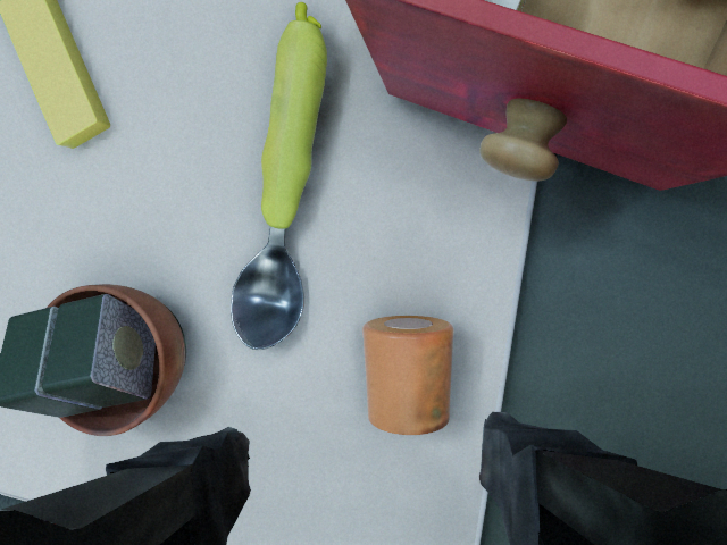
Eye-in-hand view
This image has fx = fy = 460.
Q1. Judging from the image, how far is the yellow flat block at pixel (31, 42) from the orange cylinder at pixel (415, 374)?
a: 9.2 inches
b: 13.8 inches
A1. a

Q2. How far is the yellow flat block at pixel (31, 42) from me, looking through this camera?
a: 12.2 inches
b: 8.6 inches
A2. b

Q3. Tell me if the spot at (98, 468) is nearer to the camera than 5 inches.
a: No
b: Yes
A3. a

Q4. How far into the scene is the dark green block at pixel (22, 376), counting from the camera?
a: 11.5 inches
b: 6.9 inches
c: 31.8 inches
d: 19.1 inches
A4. b

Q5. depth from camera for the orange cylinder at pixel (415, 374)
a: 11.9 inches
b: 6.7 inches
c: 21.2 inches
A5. b

